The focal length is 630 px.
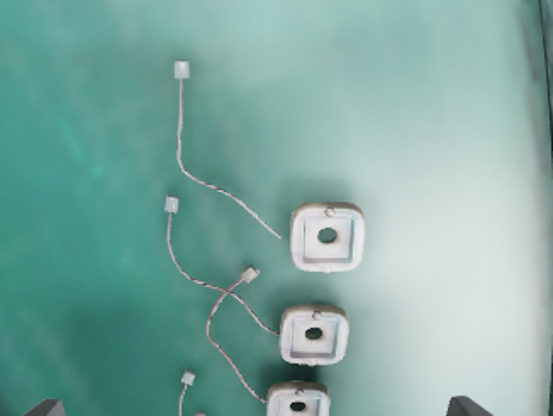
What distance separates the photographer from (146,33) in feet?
0.617

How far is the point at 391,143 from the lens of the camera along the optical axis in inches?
8.07

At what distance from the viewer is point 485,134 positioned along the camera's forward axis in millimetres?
204

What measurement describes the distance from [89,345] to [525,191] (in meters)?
0.177

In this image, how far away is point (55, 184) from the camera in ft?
0.684

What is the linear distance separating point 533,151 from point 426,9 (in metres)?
0.063

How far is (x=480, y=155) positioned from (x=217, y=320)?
0.373 ft

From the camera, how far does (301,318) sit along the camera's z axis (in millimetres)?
219

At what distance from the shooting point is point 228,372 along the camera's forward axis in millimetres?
244

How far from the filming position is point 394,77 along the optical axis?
196mm

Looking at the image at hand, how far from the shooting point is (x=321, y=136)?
0.669ft

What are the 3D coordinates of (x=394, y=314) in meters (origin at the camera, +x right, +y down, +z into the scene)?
(0.045, 0.040, 0.234)

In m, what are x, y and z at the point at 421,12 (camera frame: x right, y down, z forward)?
(0.045, -0.062, 0.187)

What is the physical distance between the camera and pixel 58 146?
20.3 cm

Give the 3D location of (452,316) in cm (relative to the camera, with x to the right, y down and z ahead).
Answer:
(6.9, 4.1, 23.5)
